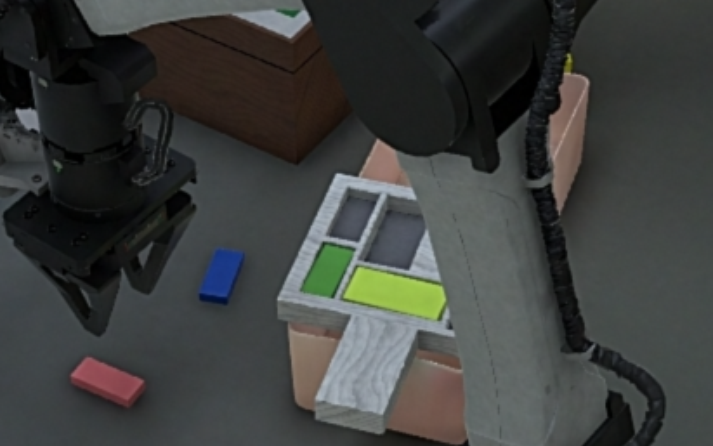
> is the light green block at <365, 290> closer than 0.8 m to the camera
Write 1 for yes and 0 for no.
0
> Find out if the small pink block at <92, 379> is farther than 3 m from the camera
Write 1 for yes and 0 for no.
0
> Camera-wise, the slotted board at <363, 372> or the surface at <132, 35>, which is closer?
I'd say the slotted board at <363, 372>.
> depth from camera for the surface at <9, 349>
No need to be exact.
Maybe 1.5 m.
